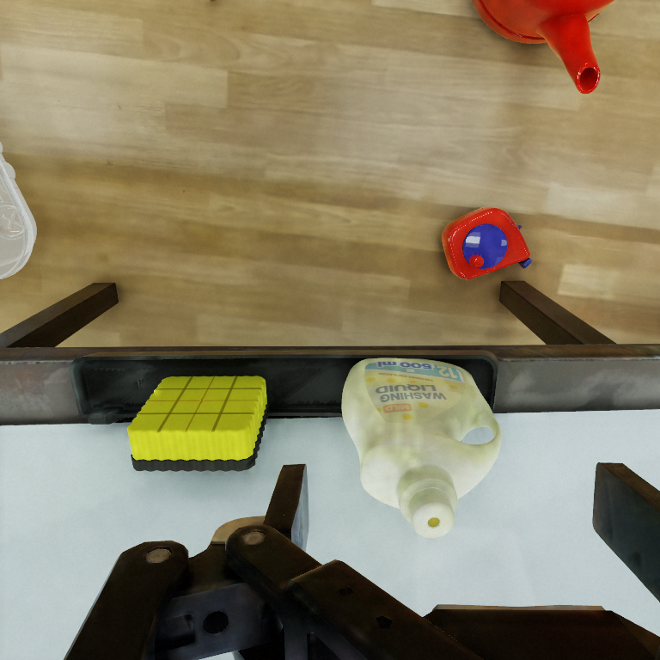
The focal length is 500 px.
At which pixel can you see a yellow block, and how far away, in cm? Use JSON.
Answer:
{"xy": [201, 406], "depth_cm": 22.0}

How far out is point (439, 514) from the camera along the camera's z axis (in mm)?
156

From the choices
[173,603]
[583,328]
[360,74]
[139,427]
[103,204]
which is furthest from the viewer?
[103,204]

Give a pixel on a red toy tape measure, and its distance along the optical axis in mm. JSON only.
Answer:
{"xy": [493, 241], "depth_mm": 390}

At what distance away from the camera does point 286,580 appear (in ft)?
0.297

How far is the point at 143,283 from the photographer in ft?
1.447

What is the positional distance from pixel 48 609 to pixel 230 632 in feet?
0.536

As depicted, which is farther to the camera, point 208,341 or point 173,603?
point 208,341

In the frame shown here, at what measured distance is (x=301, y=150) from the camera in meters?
0.401

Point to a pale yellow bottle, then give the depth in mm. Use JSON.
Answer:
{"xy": [430, 466], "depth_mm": 168}

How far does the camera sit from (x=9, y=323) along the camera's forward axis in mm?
457

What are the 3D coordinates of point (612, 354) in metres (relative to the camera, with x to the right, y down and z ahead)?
(0.140, 0.012, 0.248)

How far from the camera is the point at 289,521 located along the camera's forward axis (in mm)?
116

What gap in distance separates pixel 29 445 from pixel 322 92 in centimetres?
31.2

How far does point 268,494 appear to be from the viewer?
0.235 metres

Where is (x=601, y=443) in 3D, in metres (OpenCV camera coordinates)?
(0.130, 0.054, 0.239)

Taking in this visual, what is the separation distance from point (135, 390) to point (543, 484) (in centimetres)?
20.1

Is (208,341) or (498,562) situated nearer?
(498,562)

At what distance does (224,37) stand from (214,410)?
30.1 cm

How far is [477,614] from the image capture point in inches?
3.38
